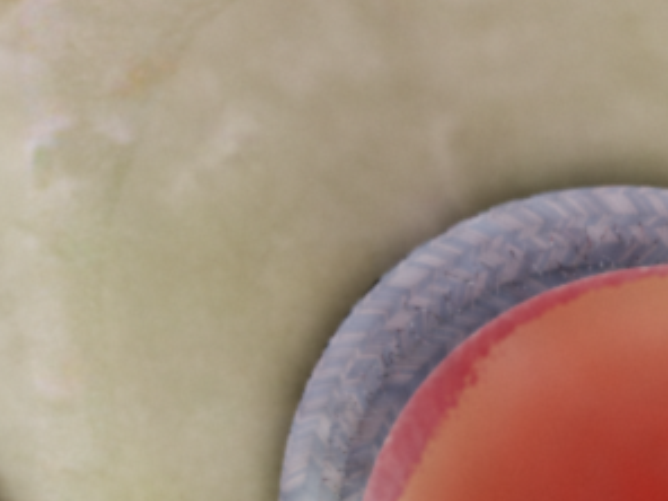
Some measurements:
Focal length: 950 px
**Question:** Camera distance of the spot at pixel [493, 292]?
**Answer:** Roughly 143 mm from the viewpoint.

**Question:** Camera distance of the spot at pixel [197, 350]?
**Answer:** Roughly 153 mm from the viewpoint.

**Question:** Camera distance of the spot at pixel [339, 484]?
**Answer:** Roughly 149 mm from the viewpoint.

**Question:** Camera distance of the spot at pixel [612, 32]?
**Answer:** Roughly 142 mm from the viewpoint.

**Question:** Camera distance of the spot at pixel [82, 427]?
**Answer:** Roughly 156 mm from the viewpoint.

